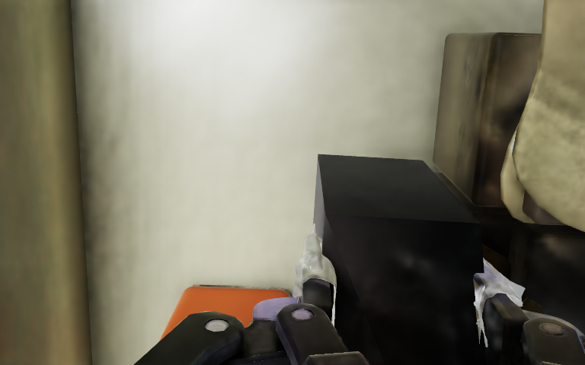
### Which is the more faraway one, the spot at (4, 360) or the spot at (475, 14)?
the spot at (475, 14)

### In this picture, how far from the camera is the spot at (426, 6)?
32.6 cm

### Need to know if the spot at (354, 250) is further from the camera than the spot at (167, 252). Reply YES or NO.
NO

### camera to the spot at (76, 355) distance pls
36.1 cm

### need distance the spot at (132, 246) to the spot at (354, 250)
24.7 cm

